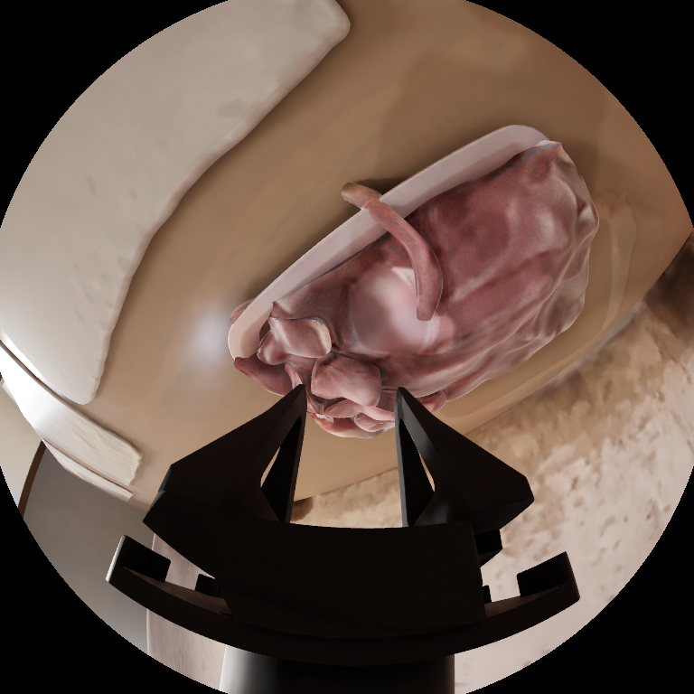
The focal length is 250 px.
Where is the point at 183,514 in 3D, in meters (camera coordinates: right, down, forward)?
(-0.034, 0.035, 0.037)

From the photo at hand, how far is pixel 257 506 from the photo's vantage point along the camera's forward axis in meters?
0.06

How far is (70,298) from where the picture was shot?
0.310ft

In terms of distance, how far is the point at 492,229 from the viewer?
0.08 metres

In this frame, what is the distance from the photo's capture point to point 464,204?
82 millimetres

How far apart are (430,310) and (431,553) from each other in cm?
8.2

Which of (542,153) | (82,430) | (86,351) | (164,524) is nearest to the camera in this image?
(164,524)

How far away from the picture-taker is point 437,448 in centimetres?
6.2

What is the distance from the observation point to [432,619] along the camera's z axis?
2.2 cm

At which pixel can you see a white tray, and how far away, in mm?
(320,258), 98 mm

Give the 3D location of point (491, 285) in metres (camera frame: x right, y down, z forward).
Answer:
(0.056, -0.024, 0.086)

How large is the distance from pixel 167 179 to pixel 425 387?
0.16m

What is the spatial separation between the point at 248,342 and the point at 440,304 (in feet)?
0.32

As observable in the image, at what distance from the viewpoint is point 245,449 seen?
0.06m

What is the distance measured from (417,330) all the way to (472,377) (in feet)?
0.20

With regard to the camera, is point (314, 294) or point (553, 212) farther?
point (314, 294)

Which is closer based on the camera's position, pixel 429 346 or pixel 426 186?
pixel 426 186

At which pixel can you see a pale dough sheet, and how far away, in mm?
(104, 480), 423 mm

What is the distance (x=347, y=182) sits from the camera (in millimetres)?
89
